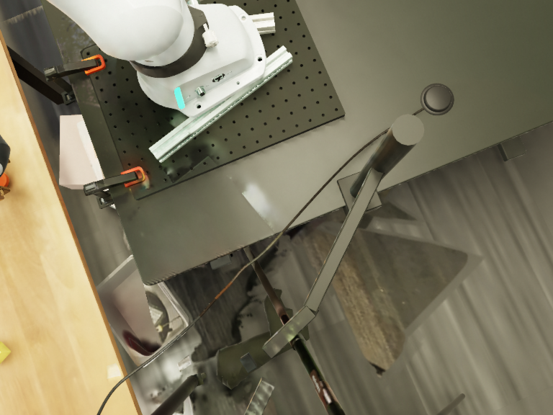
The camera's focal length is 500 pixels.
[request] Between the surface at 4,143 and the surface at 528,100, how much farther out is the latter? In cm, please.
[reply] 21.5
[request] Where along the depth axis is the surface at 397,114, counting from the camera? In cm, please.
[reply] 91.1
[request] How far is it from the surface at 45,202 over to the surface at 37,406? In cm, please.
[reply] 37.9
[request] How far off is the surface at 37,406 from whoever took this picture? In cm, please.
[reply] 92.6
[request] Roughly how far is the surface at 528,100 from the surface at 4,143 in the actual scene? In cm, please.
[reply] 85.7
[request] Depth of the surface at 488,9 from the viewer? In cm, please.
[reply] 92.9
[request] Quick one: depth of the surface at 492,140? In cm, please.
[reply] 89.8
